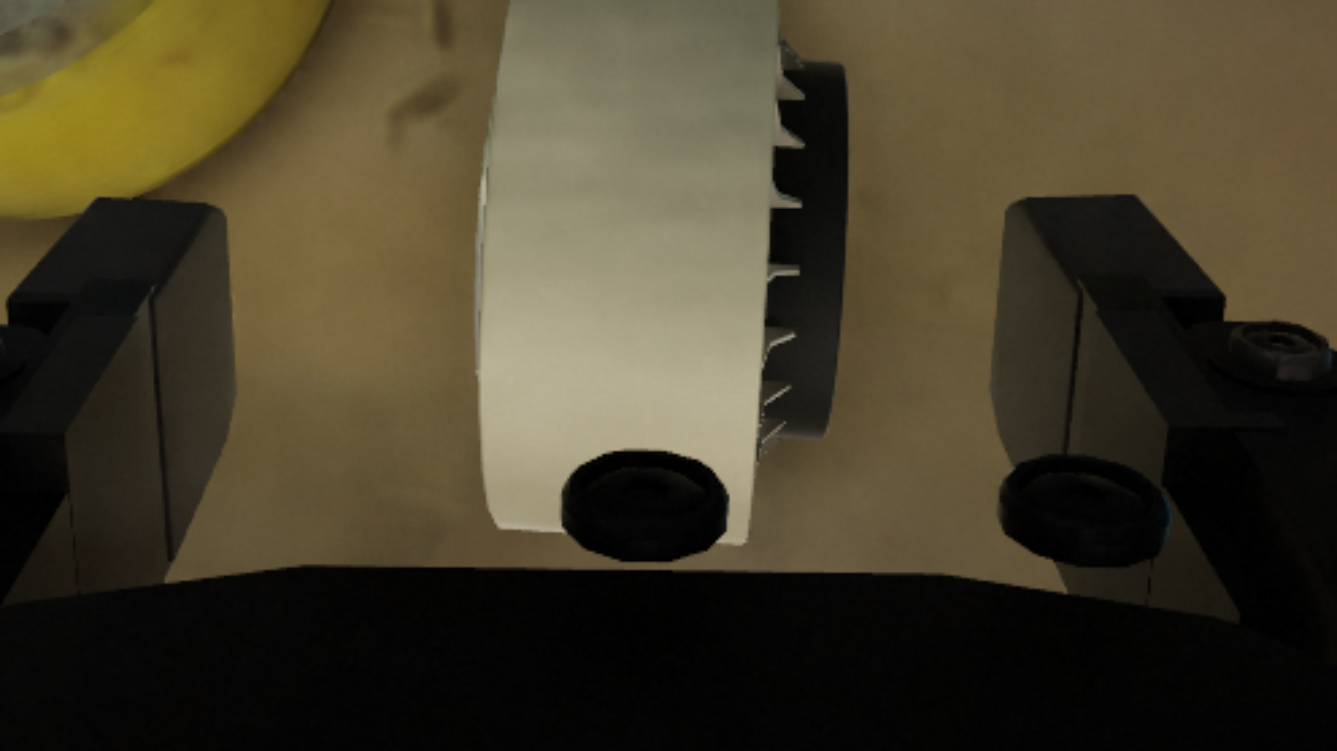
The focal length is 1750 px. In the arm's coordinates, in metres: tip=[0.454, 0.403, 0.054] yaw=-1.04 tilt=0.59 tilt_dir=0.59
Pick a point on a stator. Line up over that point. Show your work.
Stator: pixel (736, 212)
Spot straight below the gripper: (638, 401)
Error right in the picture ~ 0.010 m
Error up in the picture ~ 0.017 m
Picture right, in the arm's axes = (cos(yaw), sin(yaw)) = (cos(-1.04), sin(-1.04)) = (0.506, -0.862)
Picture up, in the arm's axes = (-sin(yaw), cos(yaw)) = (0.862, 0.506)
Move = error right * picture right + error up * picture up = 0.010 * (0.506, -0.862) + 0.017 * (0.862, 0.506) = (0.020, 0.000) m
New position = tip + move = (0.454, 0.403) + (0.020, 0.000) = (0.474, 0.403) m
Length of the move = sqrt(0.020**2 + 0.000**2) = 0.02000 m
Lined up to begin with (within 0.02 m)? 0.02000 >= 0.02, so no
